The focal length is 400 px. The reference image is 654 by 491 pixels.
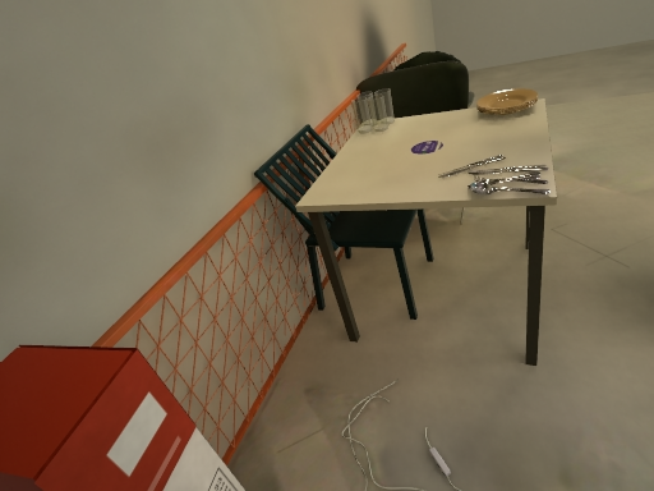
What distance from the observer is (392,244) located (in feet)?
5.230

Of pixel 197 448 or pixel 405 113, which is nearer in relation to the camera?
pixel 197 448

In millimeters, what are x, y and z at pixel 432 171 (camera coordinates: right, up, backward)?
(358, 249, -1346)

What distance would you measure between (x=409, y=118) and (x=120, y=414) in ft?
5.473

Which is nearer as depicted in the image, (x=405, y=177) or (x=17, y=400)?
(x=17, y=400)

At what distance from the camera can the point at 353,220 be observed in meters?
1.812

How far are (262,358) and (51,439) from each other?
1161 mm

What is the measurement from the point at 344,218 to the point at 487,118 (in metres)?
0.731

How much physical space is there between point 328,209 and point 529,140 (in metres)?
0.726

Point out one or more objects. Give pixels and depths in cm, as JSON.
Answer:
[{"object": "clear glass", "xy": [362, 120], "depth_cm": 179.6}, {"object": "tan plate", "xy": [503, 101], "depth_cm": 164.8}]

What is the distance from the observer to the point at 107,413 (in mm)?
563

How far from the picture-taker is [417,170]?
138.4 cm

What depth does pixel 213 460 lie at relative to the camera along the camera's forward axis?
0.779m

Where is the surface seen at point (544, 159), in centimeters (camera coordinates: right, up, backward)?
(67.3, 26.6, -122.4)

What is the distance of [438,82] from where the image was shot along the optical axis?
232.2cm

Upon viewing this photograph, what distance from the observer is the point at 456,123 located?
164.8 cm

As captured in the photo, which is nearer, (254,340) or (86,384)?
(86,384)

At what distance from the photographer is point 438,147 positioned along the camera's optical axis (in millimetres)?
1495
